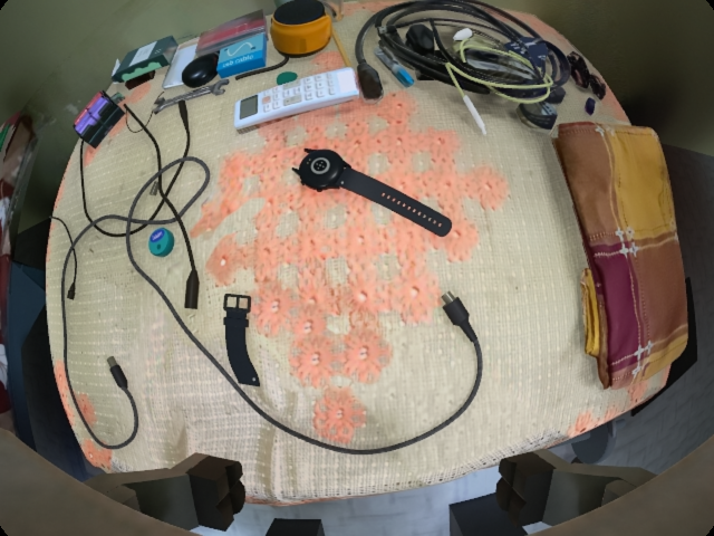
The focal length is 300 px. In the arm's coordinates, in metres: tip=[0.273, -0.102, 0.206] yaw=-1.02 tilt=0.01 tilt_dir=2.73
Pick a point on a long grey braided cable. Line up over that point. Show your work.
Long grey braided cable: pixel (456, 316)
Where the gripper would land: (369, 378)
Error right in the image: about 0.076 m
Error up in the image: about 0.053 m
Image right, in the arm's axes = (cos(yaw), sin(yaw)) = (cos(-1.02), sin(-1.02)) = (0.523, -0.852)
Image up, in the arm's axes = (-sin(yaw), cos(yaw)) = (0.852, 0.523)
Move = error right * image right + error up * image up = 0.076 * (0.523, -0.852) + 0.053 * (0.852, 0.523) = (0.085, -0.037) m
Goal = tip + move = (0.273, -0.102) + (0.085, -0.037) = (0.358, -0.139) m
Distance to move = sqrt(0.085^2 + (-0.037)^2) = 0.093 m
Lined up already (within 0.02 m)? 0.093 >= 0.02, so no
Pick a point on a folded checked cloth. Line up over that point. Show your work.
Folded checked cloth: pixel (614, 304)
Where the gripper would land: (369, 378)
Error right in the image: about 0.257 m
Error up in the image: about 0.053 m
Image right, in the arm's axes = (cos(yaw), sin(yaw)) = (cos(-1.02), sin(-1.02)) = (0.523, -0.852)
Image up, in the arm's axes = (-sin(yaw), cos(yaw)) = (0.852, 0.523)
Move = error right * image right + error up * image up = 0.257 * (0.523, -0.852) + 0.053 * (0.852, 0.523) = (0.180, -0.191) m
Goal = tip + move = (0.273, -0.102) + (0.180, -0.191) = (0.453, -0.293) m
Distance to move = sqrt(0.180^2 + (-0.191)^2) = 0.262 m
Lined up already (within 0.02 m)? 0.262 >= 0.02, so no
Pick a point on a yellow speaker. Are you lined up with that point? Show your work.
Yellow speaker: pixel (306, 29)
Where the gripper would land: (369, 378)
Error right in the image: about -0.067 m
Error up in the image: about 0.385 m
Image right, in the arm's axes = (cos(yaw), sin(yaw)) = (cos(-1.02), sin(-1.02)) = (0.523, -0.852)
Image up, in the arm's axes = (-sin(yaw), cos(yaw)) = (0.852, 0.523)
Move = error right * image right + error up * image up = -0.067 * (0.523, -0.852) + 0.385 * (0.852, 0.523) = (0.293, 0.258) m
Goal = tip + move = (0.273, -0.102) + (0.293, 0.258) = (0.566, 0.156) m
Distance to move = sqrt(0.293^2 + 0.258^2) = 0.390 m
Lined up (within 0.02 m)? 0.390 >= 0.02, so no
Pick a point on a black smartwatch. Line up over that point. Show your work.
Black smartwatch: pixel (333, 174)
Where the gripper would land: (369, 378)
Error right in the image: about -0.032 m
Error up in the image: about 0.190 m
Image right, in the arm's axes = (cos(yaw), sin(yaw)) = (cos(-1.02), sin(-1.02)) = (0.523, -0.852)
Image up, in the arm's axes = (-sin(yaw), cos(yaw)) = (0.852, 0.523)
Move = error right * image right + error up * image up = -0.032 * (0.523, -0.852) + 0.190 * (0.852, 0.523) = (0.145, 0.127) m
Goal = tip + move = (0.273, -0.102) + (0.145, 0.127) = (0.418, 0.025) m
Distance to move = sqrt(0.145^2 + 0.127^2) = 0.193 m
Lined up already (within 0.02 m)? 0.193 >= 0.02, so no
